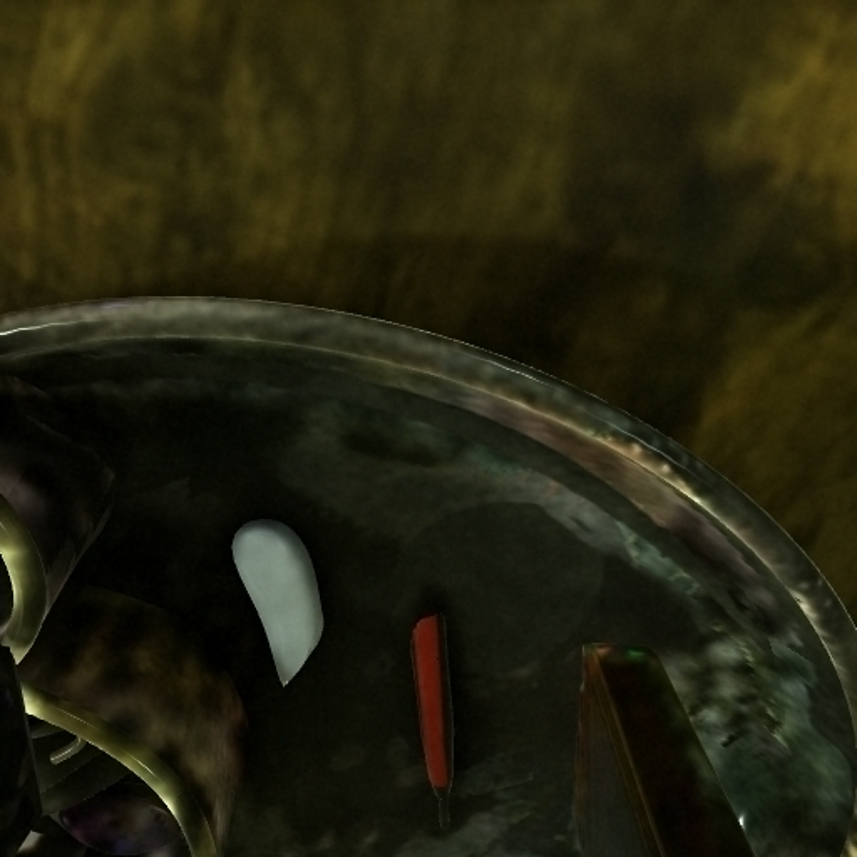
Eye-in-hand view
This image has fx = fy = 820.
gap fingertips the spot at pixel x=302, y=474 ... 9.2 cm
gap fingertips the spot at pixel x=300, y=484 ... 9.4 cm
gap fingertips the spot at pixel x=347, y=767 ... 16.5 cm
